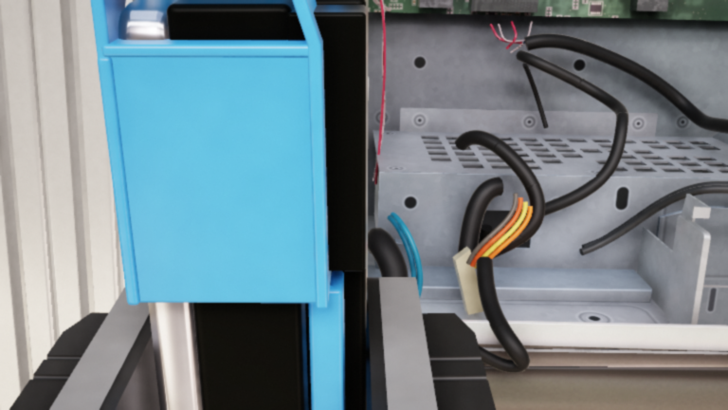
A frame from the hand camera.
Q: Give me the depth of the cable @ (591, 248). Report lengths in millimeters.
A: About 338mm.
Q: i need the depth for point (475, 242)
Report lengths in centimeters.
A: About 32.2cm.
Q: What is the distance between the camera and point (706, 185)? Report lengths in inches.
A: About 12.1in.
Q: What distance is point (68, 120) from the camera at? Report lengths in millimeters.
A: About 432mm.
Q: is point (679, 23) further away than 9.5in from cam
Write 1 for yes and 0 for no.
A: 1
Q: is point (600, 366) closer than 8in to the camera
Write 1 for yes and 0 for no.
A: 0
